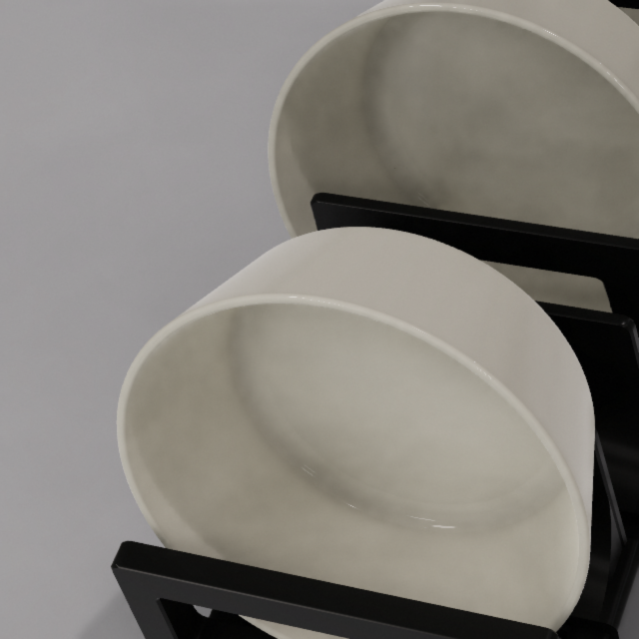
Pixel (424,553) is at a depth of 632mm.
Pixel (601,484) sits 619mm from the camera.
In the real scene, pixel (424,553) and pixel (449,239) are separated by 84mm, point to point.
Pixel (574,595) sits 574mm from the camera.
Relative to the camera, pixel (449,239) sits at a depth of 658mm.
